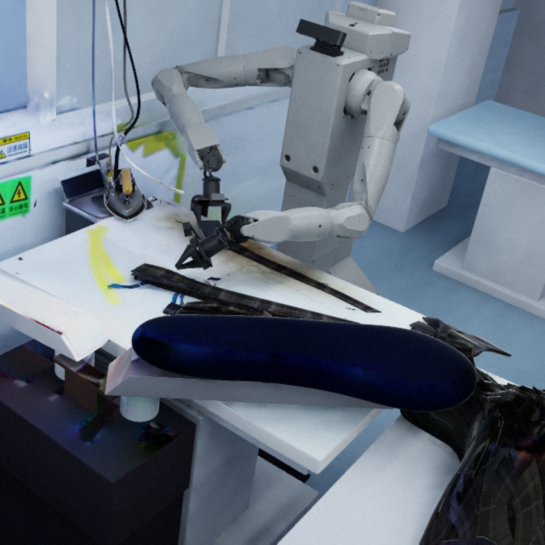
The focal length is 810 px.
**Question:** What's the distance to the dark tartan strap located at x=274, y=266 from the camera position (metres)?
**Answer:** The dark tartan strap located at x=274, y=266 sits about 2.64 meters away.

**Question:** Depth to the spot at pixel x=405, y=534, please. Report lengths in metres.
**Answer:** About 1.80 meters from the camera.

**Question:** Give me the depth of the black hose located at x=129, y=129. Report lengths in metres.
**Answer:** I'd say 2.87 meters.

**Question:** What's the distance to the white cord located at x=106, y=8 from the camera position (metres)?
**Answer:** The white cord located at x=106, y=8 sits about 2.57 meters away.

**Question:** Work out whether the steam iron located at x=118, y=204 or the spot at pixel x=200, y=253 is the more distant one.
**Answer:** The steam iron located at x=118, y=204.

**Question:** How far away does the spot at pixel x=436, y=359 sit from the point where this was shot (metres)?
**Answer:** The depth is 1.99 meters.

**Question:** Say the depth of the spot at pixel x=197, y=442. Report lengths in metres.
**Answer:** It's roughly 2.17 meters from the lens.

